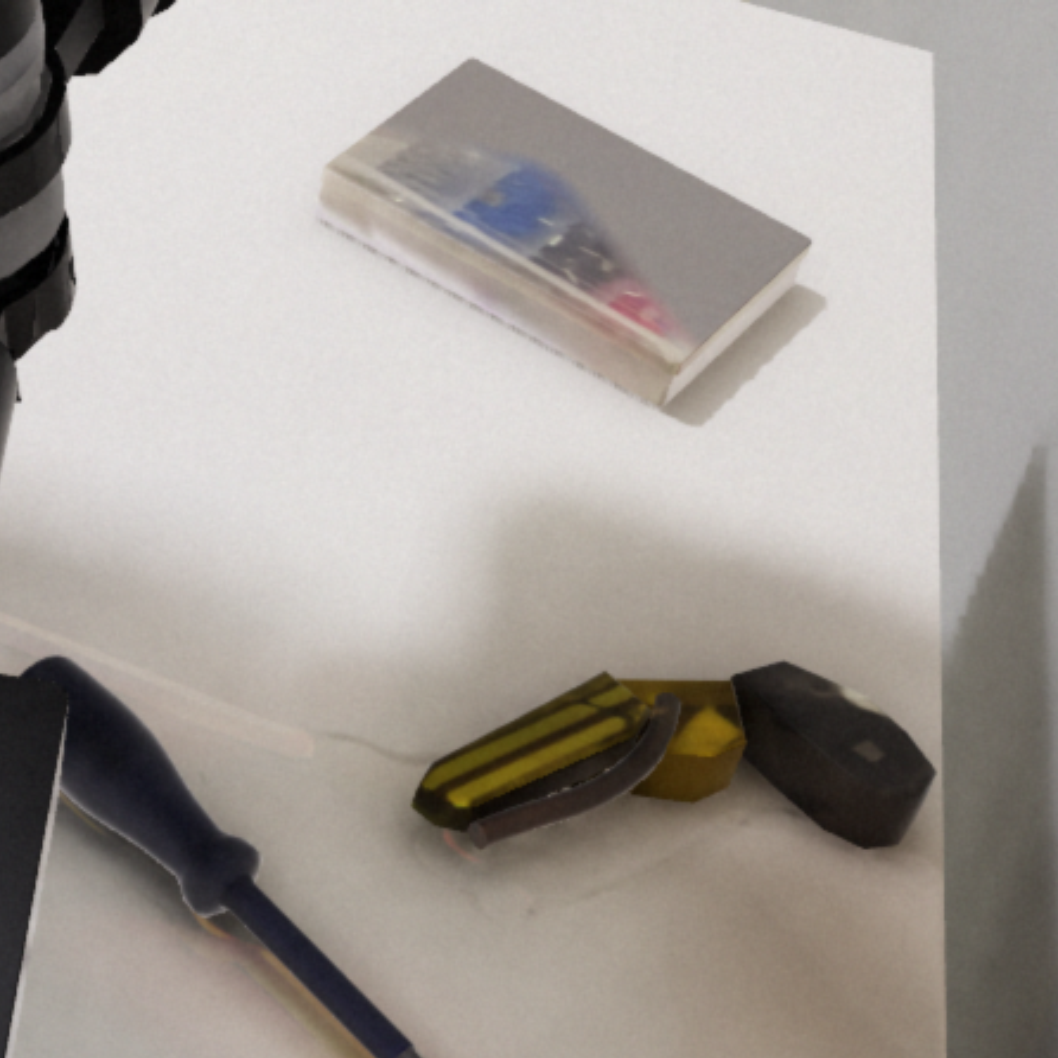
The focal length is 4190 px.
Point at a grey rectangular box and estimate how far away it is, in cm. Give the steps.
Position in the image: (589, 219)
Edge pixels: (379, 125), (746, 329)
Size in the image = √((746 - 379)² + (329 - 125)²) = 420 px
True size ≈ 15.5 cm
Depth = focal length × true size / size in the image = 4190 × 15.5 / 420 = 154.6 cm
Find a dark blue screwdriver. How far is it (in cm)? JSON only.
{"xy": [145, 802], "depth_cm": 123.2}
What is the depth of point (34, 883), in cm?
94.8
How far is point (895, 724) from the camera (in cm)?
134.4
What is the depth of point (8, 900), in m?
0.944
